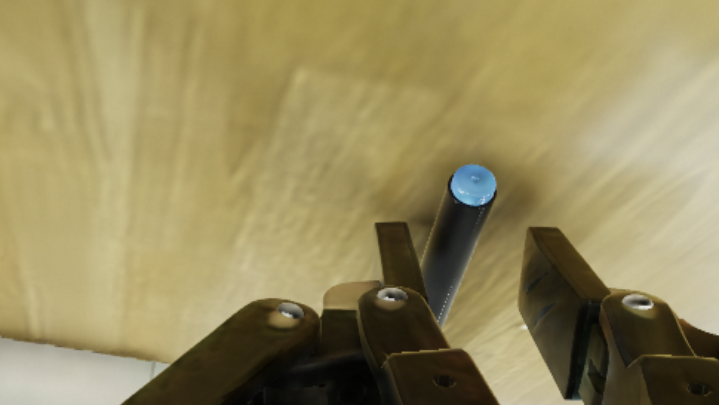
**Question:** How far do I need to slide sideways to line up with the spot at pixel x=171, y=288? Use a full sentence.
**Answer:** The side offset from the fingertips to the spot at pixel x=171, y=288 works out to 74 mm left.

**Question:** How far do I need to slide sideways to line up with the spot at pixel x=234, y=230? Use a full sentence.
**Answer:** The side offset from the fingertips to the spot at pixel x=234, y=230 works out to 53 mm left.

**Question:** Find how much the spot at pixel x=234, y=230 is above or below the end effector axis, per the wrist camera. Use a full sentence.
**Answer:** The gripper's vertical error to the spot at pixel x=234, y=230, expressed in its own frame, is 4 mm up.

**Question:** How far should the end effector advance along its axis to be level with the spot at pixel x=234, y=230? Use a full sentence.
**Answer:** The approach-axis offset between the TCP and the spot at pixel x=234, y=230 is 8 mm.

